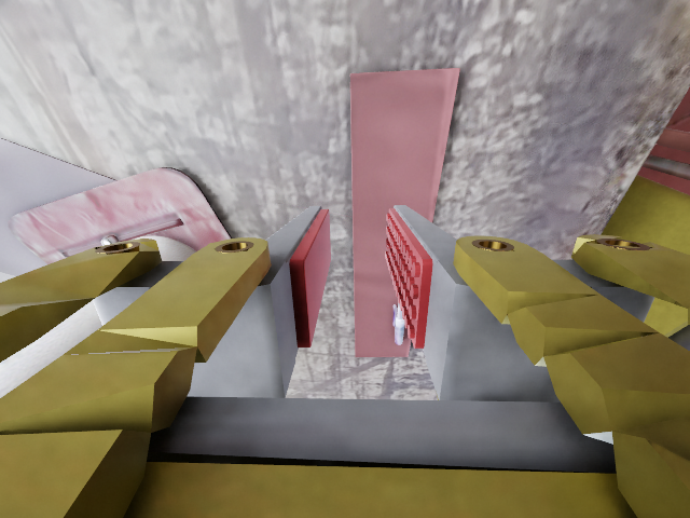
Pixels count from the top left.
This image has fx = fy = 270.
gripper-frame offset to the spot at pixel 58,167 ... Left 23.6 centimetres / up 2.1 centimetres / forward 11.5 centimetres
the spot at pixel 635,215 left or right of hand ... Right
axial distance tip to the spot at pixel 635,215 ... 20.9 centimetres
the spot at pixel 197,226 lateral position vs fingertips ... Left 13.8 centimetres
forward end effector travel left to the spot at pixel 197,226 ... 12.4 centimetres
